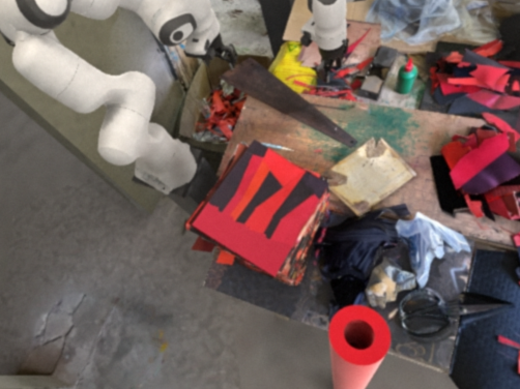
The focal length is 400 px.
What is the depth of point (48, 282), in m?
2.309
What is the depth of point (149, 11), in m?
1.100
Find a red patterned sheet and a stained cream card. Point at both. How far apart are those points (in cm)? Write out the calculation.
Red patterned sheet: pixel (279, 213), depth ≈ 96.2 cm
Stained cream card: pixel (377, 170), depth ≈ 116.8 cm
Offset in the image plane ≈ 33.8 cm
Depth offset = 116.8 - 96.2 = 20.6 cm
Total distance = √(offset in the image plane² + depth offset²) = √(33.8² + 20.6²) = 39.6 cm
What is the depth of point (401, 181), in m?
1.136
